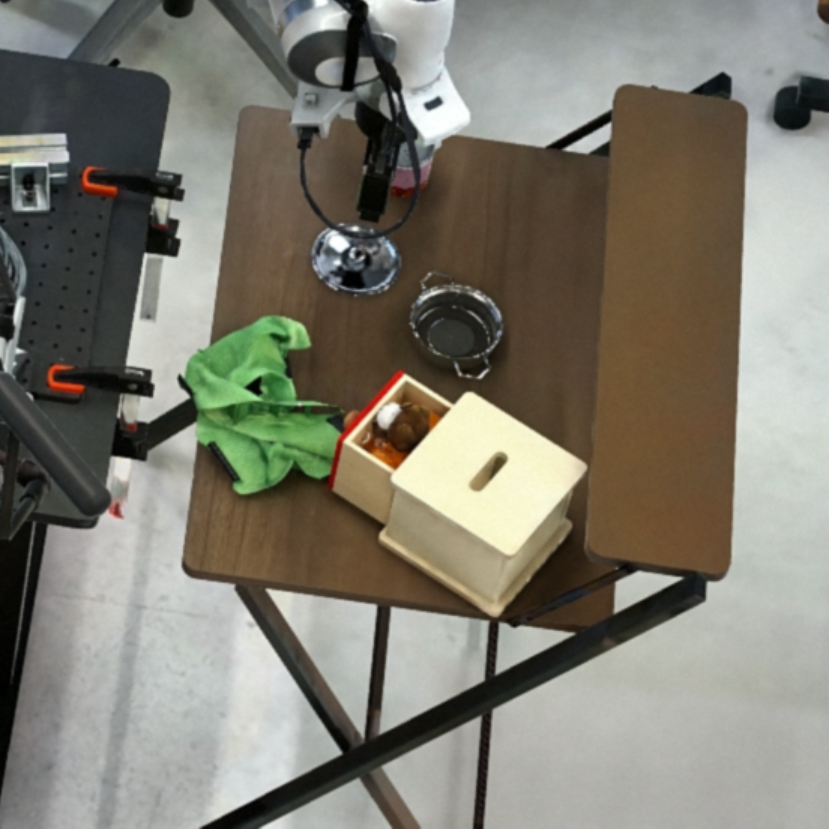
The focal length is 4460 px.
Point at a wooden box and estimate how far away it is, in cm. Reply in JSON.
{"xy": [460, 484], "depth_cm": 453.1}
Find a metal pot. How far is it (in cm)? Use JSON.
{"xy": [460, 319], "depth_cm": 479.5}
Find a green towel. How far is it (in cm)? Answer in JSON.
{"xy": [268, 452], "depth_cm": 463.7}
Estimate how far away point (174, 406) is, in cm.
556.3
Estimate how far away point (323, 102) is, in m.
4.623
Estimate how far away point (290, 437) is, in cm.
465.6
